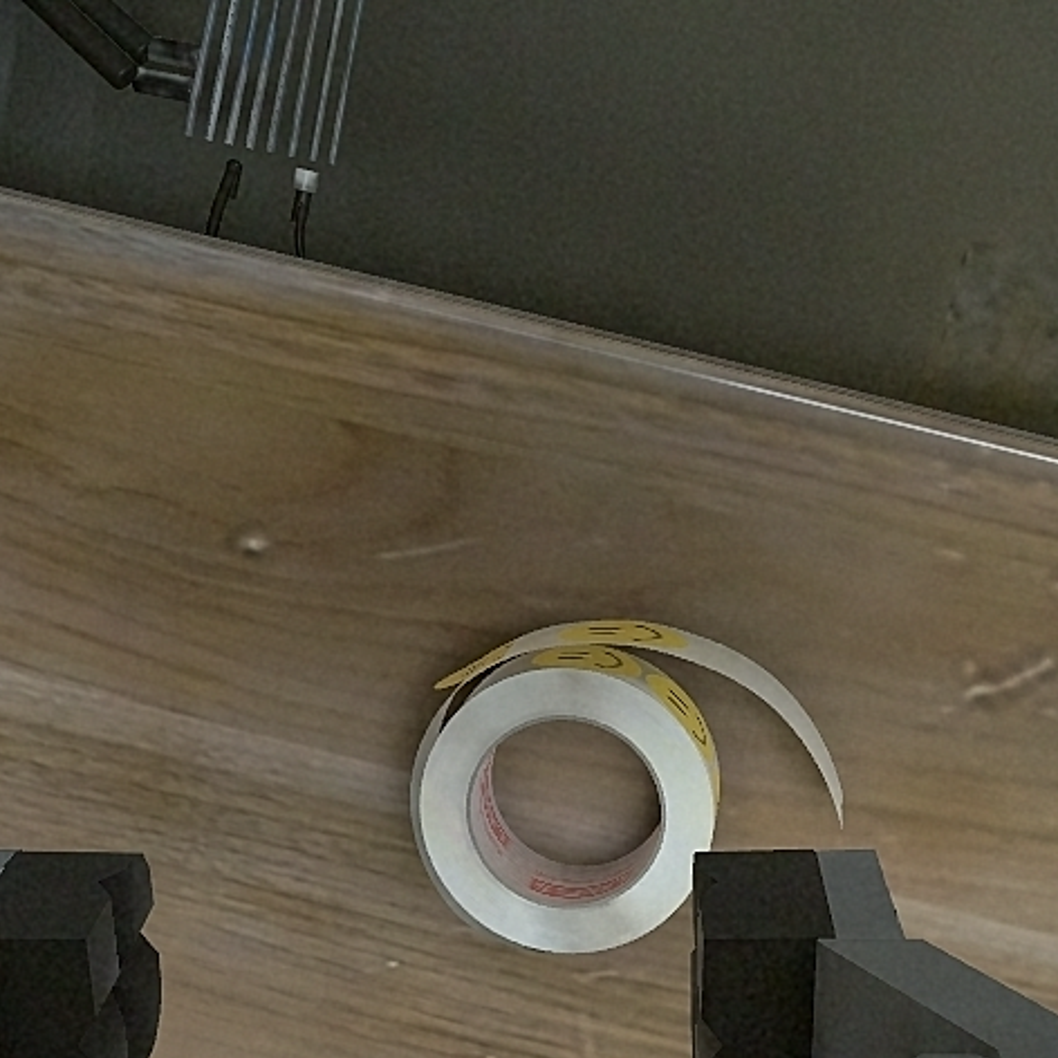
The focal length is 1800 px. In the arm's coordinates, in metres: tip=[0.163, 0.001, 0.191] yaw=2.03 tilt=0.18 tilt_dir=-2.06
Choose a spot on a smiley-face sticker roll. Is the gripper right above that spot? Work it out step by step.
Smiley-face sticker roll: pixel (494, 861)
Going straight down, the gripper lands at: (667, 511)
Error right in the image ≈ -0.038 m
Error up in the image ≈ -0.076 m
Image right, in the arm's axes = (cos(yaw), sin(yaw)) = (cos(2.03), sin(2.03)) = (-0.443, 0.896)
Image up, in the arm's axes = (-sin(yaw), cos(yaw)) = (-0.896, -0.443)
Move = error right × image right + error up × image up = -0.038 × (-0.443, 0.896) + (-0.076) × (-0.896, -0.443) = (0.085, 0.000) m
Target = tip + move = (0.163, 0.001) + (0.085, 0.000) = (0.248, 0.001) m
Length of the move = √(0.085² + 0.000²) = 0.085 m
Lined up (within 0.02 m)? 0.085 ≥ 0.02, so no
